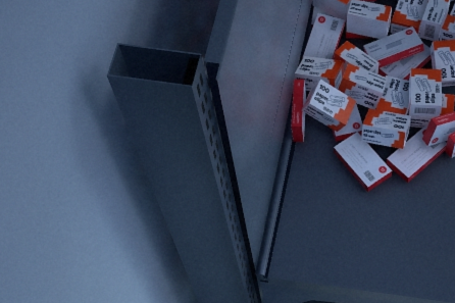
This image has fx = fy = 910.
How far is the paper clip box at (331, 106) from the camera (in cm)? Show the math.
Actual size ≈ 5.5 cm
Opposite edges: (309, 93), (348, 117)
Apparent size = √((348 − 309)² + (117 − 93)²) = 46 px
Distance from the camera = focal length × actual size / apparent size = 910 × 5.5 / 46 = 108.8 cm
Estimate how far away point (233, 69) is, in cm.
75.0
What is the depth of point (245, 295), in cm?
105.8
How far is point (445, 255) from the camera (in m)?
1.035
